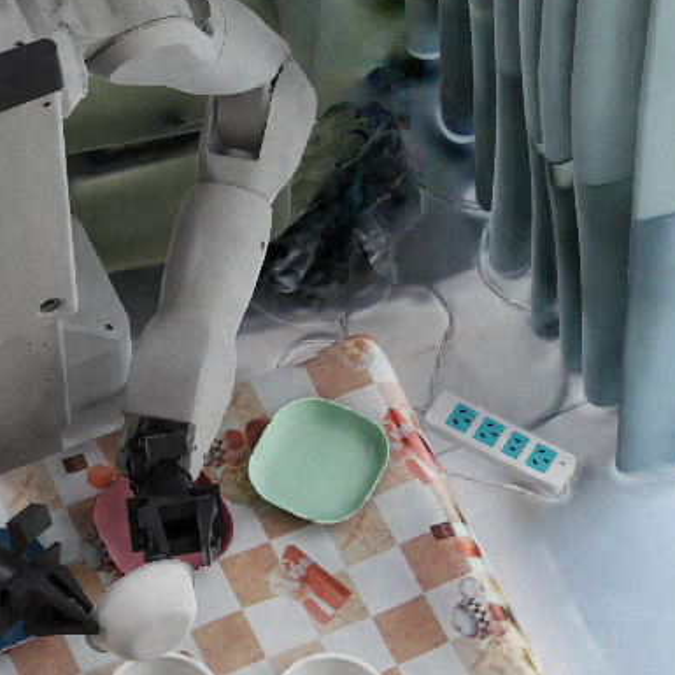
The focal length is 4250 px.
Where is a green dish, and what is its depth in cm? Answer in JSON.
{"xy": [335, 460], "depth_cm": 478.4}
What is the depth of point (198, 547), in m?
4.577
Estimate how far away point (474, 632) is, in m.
4.683
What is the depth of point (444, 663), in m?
4.670
